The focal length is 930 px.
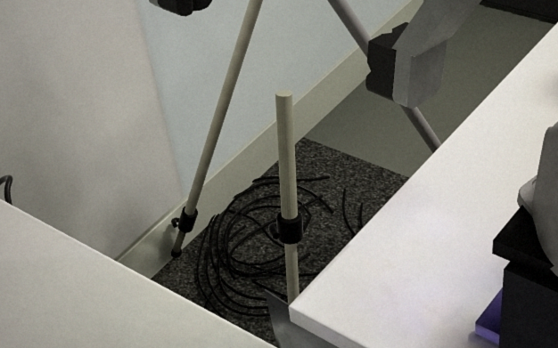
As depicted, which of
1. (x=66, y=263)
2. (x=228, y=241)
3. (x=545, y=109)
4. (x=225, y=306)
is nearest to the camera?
(x=66, y=263)

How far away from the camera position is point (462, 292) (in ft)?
3.055

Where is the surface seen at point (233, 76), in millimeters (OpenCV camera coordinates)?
(-77, -166, 1600)

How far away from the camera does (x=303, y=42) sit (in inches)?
86.08

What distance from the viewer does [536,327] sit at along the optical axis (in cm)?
72.9

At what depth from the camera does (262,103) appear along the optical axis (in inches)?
84.07

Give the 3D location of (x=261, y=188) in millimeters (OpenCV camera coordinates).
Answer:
(-41, 33, 2178)

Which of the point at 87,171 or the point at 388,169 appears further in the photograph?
the point at 388,169

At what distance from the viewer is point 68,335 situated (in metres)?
0.709

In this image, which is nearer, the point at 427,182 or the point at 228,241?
the point at 427,182

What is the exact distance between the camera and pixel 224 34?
1938mm

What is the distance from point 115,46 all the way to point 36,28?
0.192 m

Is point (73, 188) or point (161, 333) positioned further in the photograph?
point (73, 188)

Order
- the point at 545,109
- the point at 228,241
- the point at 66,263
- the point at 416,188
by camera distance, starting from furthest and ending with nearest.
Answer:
the point at 228,241 > the point at 545,109 > the point at 416,188 > the point at 66,263

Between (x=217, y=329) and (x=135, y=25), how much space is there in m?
1.120

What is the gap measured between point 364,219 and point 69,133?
702 mm

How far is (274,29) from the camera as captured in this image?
6.808 ft

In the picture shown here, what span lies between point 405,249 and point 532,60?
0.371 metres

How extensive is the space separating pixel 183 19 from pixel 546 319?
4.077 ft

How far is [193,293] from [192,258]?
0.102 meters

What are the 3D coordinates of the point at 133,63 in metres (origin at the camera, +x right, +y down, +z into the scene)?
(-0.274, -0.207, 1.751)

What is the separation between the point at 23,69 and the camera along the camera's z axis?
1545 mm

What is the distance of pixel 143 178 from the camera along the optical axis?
1886 millimetres
